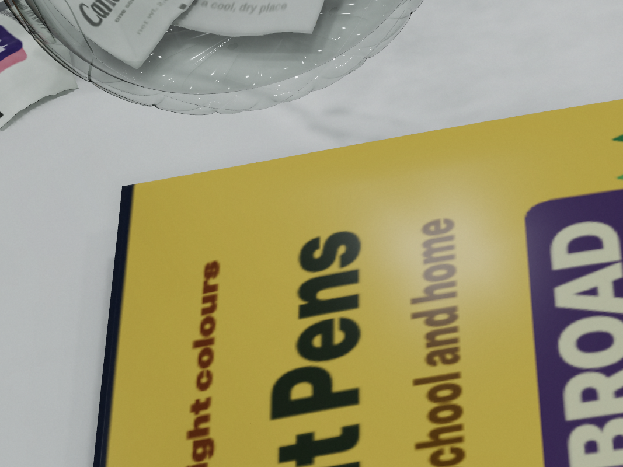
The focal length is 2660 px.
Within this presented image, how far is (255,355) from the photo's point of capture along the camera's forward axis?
543mm

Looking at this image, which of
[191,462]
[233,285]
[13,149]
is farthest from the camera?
[13,149]

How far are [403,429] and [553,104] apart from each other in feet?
0.406

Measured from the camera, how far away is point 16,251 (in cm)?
61.9

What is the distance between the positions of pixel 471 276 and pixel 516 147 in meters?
0.041

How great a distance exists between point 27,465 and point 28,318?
0.048 m

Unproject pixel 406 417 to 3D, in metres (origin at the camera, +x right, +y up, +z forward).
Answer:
(0.018, -0.036, 0.519)

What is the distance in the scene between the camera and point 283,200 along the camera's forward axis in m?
0.577

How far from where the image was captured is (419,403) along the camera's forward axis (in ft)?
1.709

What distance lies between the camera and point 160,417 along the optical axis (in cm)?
53.7

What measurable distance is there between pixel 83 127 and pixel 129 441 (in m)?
0.135

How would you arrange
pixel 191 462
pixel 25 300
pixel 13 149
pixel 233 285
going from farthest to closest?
1. pixel 13 149
2. pixel 25 300
3. pixel 233 285
4. pixel 191 462

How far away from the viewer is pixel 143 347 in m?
0.554

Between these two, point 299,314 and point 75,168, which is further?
point 75,168

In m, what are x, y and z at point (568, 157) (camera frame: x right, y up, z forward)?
(0.055, 0.016, 0.566)

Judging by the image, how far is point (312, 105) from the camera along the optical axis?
635 millimetres

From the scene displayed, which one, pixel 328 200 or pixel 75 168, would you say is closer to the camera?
pixel 328 200

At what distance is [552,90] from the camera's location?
2.026ft

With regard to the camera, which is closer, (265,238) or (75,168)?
(265,238)

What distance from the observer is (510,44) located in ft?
2.083

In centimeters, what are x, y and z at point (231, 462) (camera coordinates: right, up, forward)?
(-1.6, -4.5, 52.2)

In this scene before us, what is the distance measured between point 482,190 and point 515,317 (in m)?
0.041

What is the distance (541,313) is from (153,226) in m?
0.096
